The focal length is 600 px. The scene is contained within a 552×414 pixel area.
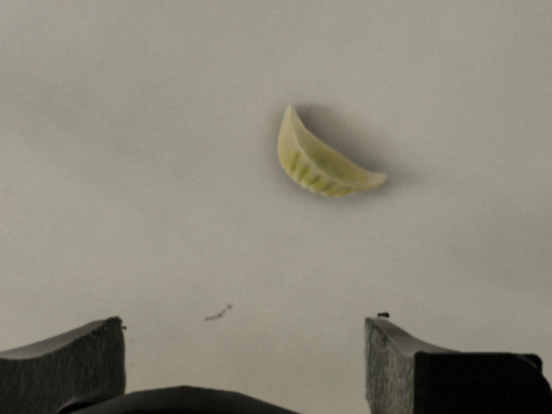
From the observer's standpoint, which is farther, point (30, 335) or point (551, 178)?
point (30, 335)

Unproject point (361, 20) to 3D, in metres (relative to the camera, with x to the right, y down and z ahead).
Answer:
(0.037, -0.081, 0.253)

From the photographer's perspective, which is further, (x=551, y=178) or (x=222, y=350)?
(x=222, y=350)

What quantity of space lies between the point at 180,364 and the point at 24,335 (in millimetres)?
84

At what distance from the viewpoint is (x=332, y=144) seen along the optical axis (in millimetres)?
278

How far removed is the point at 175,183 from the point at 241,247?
0.150 ft

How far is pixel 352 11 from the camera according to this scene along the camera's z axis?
0.251 metres

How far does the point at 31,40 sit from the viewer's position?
269mm

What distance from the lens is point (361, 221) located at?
0.962ft

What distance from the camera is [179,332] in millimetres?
329

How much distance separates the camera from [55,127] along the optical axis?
28.5cm

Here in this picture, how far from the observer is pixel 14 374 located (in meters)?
0.118

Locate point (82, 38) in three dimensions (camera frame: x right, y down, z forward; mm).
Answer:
(-85, -76, 266)

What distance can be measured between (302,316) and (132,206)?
10.3cm

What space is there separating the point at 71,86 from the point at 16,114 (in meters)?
0.031

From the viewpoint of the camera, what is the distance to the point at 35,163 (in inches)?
11.58
